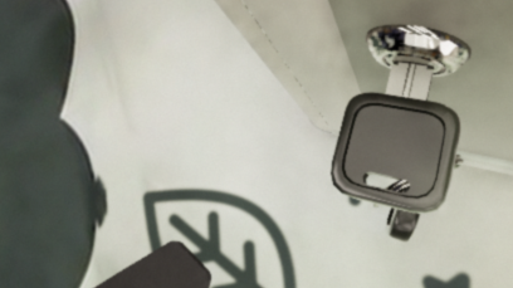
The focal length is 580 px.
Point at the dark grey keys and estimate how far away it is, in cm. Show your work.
Location: (394, 132)
Edge pixels: (352, 98), (448, 191)
Size in the image = sqrt((448 - 352)^2 + (191 - 98)^2) = 134 px
Real size: about 2.5 cm
Depth = focal length * real size / size in the image = 580 * 2.5 / 134 = 10.8 cm
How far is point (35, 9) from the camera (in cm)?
32.7
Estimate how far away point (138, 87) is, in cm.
29.6
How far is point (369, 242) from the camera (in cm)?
24.7
